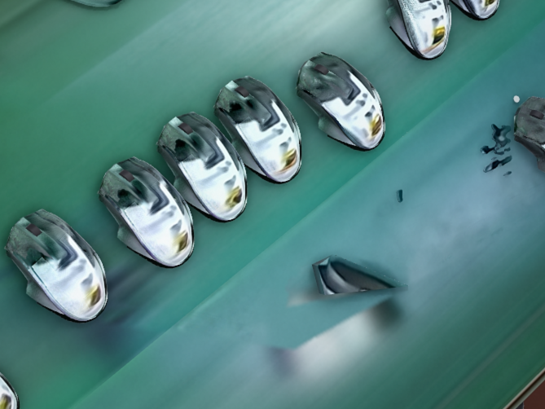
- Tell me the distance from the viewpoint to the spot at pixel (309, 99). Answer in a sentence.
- The spot at pixel (309, 99) has a depth from the camera of 173 centimeters.
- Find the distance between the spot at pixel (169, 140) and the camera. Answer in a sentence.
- Seen from the camera, the spot at pixel (169, 140) lies at a depth of 164 centimeters.
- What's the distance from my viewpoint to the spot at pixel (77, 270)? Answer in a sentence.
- From the viewpoint of this photo, the spot at pixel (77, 270) is 156 centimeters away.
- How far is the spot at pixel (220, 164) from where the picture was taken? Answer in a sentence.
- From where the picture was taken, the spot at pixel (220, 164) is about 165 centimeters away.
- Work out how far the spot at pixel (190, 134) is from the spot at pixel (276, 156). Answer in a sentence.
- Between the spot at pixel (190, 134) and the spot at pixel (276, 156), the distance is 10 centimeters.
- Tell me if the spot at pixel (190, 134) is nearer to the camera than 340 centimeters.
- yes
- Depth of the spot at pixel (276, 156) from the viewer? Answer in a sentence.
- The camera is separated from the spot at pixel (276, 156) by 168 centimeters.
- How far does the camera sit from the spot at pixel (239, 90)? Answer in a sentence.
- In this image, the depth of the spot at pixel (239, 90) is roughly 168 centimeters.
